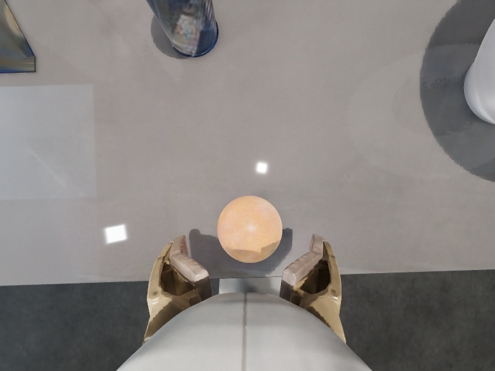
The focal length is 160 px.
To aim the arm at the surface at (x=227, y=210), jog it 1 inch to the left and 1 inch up.
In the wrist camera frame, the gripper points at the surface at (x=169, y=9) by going up.
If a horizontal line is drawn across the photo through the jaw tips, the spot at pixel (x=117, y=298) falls below it.
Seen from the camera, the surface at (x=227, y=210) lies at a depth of 8 inches.
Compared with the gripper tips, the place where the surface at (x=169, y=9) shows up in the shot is higher.
